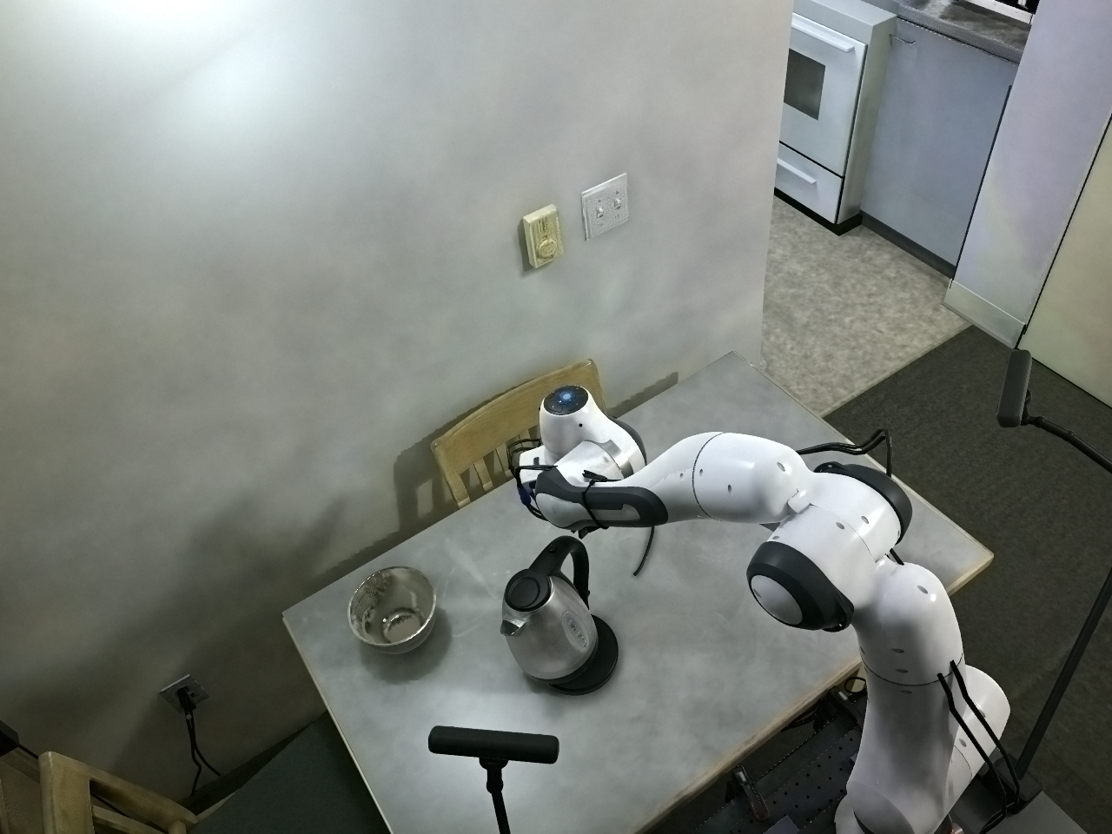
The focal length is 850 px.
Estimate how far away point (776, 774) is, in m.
1.451
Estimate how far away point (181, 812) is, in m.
1.721
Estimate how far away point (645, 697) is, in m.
1.538
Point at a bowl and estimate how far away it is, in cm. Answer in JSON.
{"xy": [396, 605], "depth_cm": 170.2}
